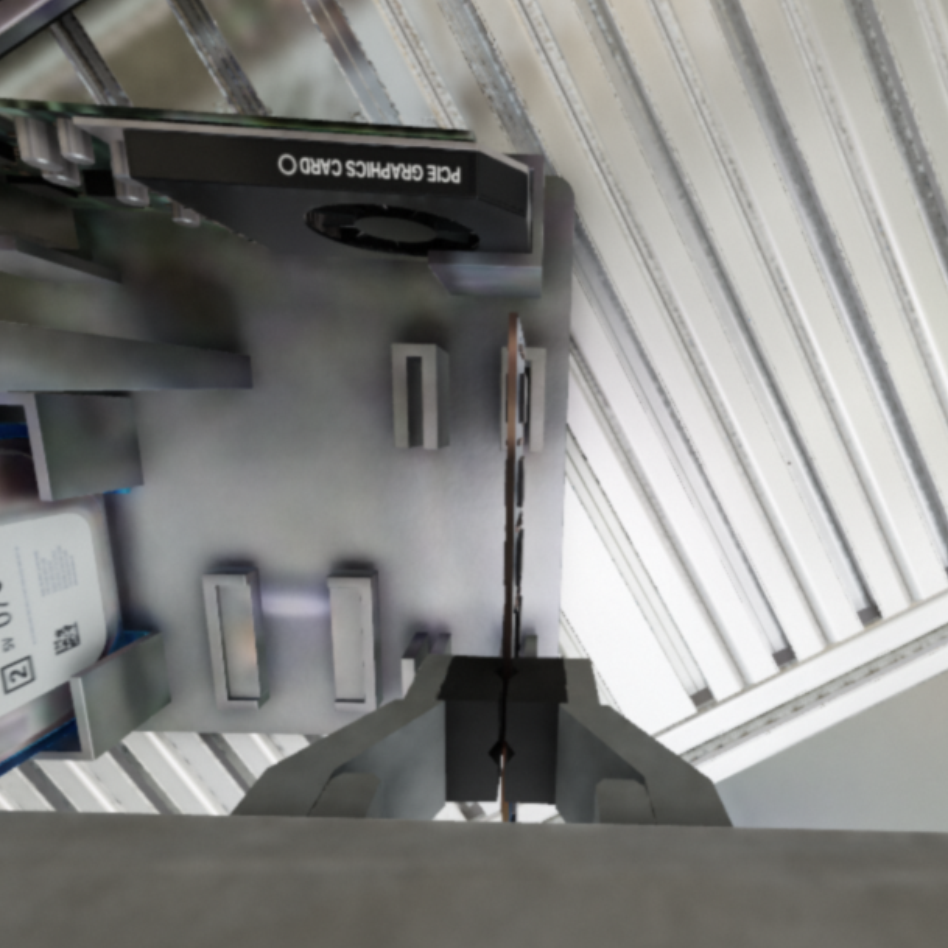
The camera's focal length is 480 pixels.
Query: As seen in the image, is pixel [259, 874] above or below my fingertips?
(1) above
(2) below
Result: 2
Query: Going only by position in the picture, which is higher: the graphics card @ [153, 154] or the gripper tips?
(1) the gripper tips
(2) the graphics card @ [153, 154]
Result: 2
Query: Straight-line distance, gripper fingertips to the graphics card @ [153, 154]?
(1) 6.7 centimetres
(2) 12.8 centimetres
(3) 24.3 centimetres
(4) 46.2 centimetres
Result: 2
